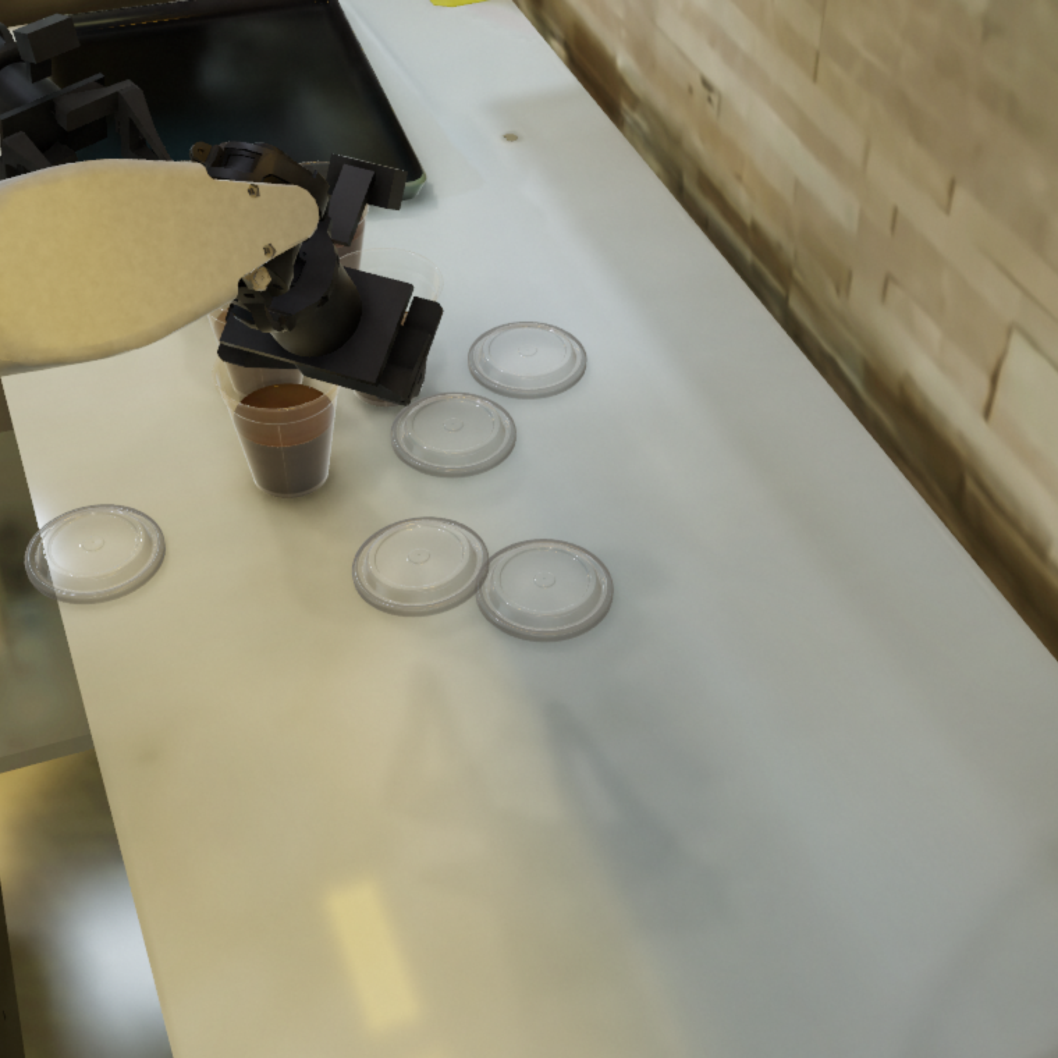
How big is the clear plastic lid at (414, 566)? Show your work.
Physical size ≈ 9.4 cm
Endpoints: (352, 566), (488, 566)
Apparent size = 488 − 352 = 136 px
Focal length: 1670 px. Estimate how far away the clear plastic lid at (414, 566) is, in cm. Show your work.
Depth = focal length × physical size ÷ apparent size = 1670 × 9.4 ÷ 136 = 115.4 cm
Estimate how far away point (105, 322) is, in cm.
78.5
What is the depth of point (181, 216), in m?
0.807
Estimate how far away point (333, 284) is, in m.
0.931
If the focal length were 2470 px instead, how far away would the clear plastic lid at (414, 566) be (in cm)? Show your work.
Depth = focal length × physical size ÷ apparent size = 2470 × 9.4 ÷ 136 = 170.7 cm
